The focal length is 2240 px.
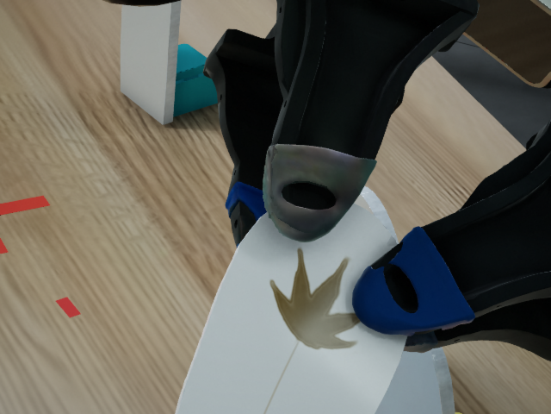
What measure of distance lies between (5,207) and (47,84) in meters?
0.125

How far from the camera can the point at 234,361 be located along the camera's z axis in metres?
0.643

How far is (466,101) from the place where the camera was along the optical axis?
118.9 centimetres

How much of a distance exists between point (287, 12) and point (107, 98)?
0.546 meters

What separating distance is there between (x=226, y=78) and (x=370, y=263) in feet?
0.282

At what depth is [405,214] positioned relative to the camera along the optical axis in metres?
1.092

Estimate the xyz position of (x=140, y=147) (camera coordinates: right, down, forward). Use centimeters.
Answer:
(-6.9, -3.0, 114.2)

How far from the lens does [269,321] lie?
650 mm

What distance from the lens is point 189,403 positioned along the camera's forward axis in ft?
2.085

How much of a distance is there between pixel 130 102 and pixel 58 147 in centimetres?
5.9

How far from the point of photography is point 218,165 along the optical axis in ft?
3.704

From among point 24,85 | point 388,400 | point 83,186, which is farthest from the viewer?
point 24,85

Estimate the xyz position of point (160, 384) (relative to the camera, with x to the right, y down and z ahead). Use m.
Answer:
(-0.050, 0.077, 0.970)

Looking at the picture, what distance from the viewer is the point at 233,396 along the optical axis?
2.098 feet

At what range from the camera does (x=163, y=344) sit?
0.996 meters

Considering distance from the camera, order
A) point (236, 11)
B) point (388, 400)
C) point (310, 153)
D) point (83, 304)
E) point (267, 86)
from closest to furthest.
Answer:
1. point (310, 153)
2. point (267, 86)
3. point (388, 400)
4. point (83, 304)
5. point (236, 11)

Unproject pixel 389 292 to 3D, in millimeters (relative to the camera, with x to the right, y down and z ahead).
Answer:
(33, 25, 655)

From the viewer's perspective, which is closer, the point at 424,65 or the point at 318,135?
the point at 318,135

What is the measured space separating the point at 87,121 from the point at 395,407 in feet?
1.099

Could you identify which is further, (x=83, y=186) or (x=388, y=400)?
(x=83, y=186)

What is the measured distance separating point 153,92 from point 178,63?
0.85 inches

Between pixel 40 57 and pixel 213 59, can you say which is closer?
pixel 213 59

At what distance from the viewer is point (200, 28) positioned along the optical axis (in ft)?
4.120
